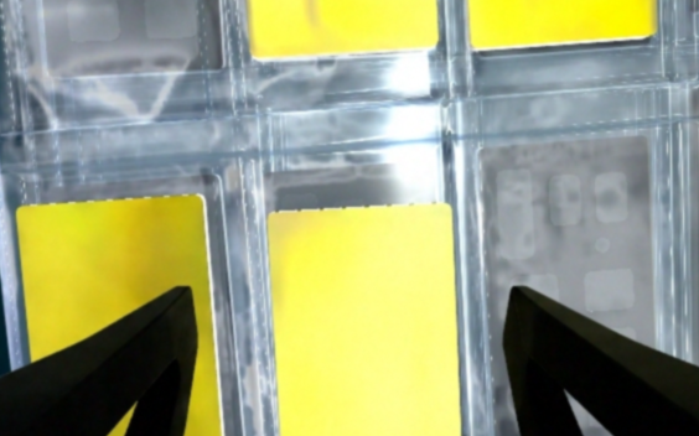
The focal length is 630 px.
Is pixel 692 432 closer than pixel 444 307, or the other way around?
pixel 692 432

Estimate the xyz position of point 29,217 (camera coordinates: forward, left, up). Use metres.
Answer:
(0.178, 0.092, 0.000)

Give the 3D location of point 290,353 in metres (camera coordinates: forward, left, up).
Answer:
(0.184, 0.017, -0.040)

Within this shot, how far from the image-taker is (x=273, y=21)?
0.581ft

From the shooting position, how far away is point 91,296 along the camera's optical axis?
7.11 inches

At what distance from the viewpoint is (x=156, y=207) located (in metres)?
0.179

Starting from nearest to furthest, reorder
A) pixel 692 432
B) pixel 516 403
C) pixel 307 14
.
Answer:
pixel 692 432 < pixel 516 403 < pixel 307 14

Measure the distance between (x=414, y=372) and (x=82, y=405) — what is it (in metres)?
0.128

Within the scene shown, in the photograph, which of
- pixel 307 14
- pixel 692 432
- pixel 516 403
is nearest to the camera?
pixel 692 432

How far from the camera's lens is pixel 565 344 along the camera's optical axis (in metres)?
0.093

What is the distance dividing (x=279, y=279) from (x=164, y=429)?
82 millimetres

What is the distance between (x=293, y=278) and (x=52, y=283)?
0.229 feet

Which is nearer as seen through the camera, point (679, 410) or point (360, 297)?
point (679, 410)

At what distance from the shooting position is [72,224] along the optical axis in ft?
0.587

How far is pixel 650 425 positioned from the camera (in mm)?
71

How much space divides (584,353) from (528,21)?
0.121m

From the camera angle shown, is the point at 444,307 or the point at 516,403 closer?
the point at 516,403

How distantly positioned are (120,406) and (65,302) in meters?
0.111

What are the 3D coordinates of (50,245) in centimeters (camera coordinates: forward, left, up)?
(17.9, 8.6, -0.8)

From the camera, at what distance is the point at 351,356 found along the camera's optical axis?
0.185m

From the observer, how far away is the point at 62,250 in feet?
0.588

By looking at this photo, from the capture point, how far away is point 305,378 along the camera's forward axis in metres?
0.185
